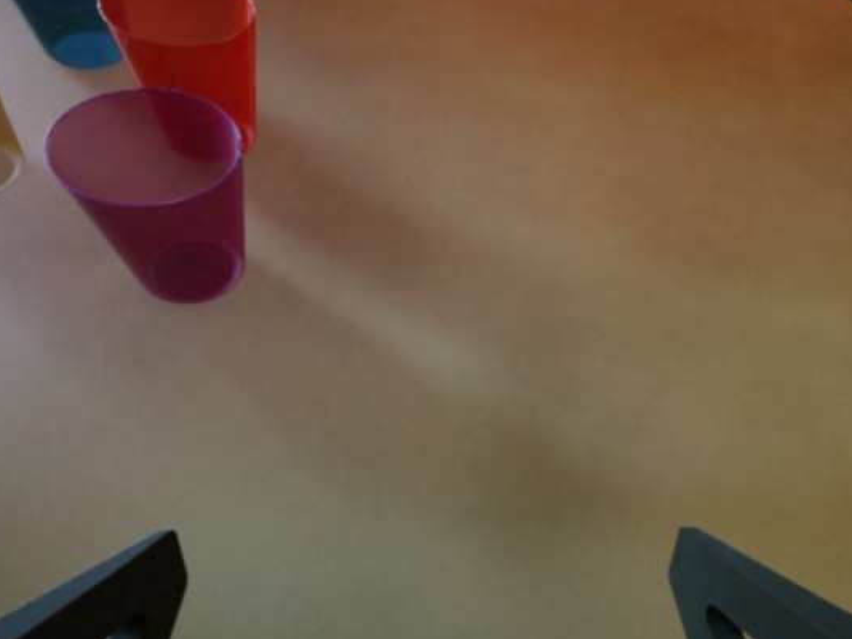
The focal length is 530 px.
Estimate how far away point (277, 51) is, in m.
0.416
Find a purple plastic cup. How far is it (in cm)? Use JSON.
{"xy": [133, 154], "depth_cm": 26.4}
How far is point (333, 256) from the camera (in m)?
0.324
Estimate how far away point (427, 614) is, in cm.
23.3
